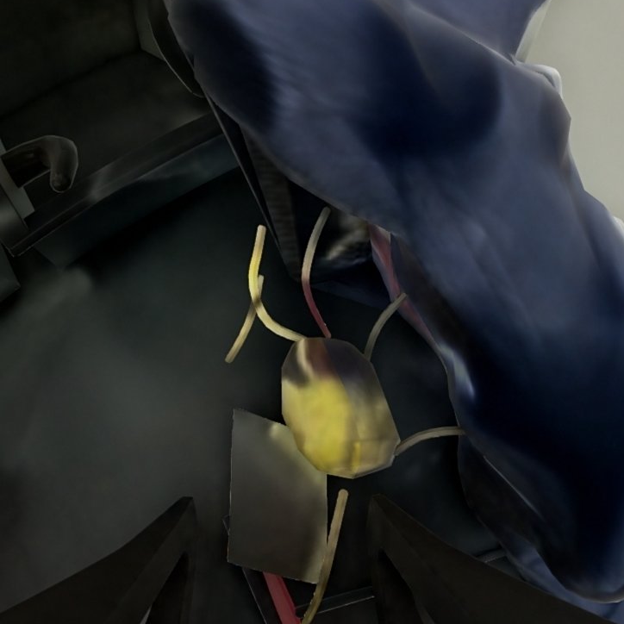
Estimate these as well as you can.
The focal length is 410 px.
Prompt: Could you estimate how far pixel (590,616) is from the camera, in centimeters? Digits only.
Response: 3.7

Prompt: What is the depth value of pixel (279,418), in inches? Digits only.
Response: 5.4

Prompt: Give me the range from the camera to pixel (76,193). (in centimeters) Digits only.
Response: 10.8

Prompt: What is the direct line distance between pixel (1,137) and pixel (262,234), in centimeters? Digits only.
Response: 25.5

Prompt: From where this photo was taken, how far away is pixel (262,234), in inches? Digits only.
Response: 4.0

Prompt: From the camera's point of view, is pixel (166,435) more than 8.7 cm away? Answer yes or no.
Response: yes

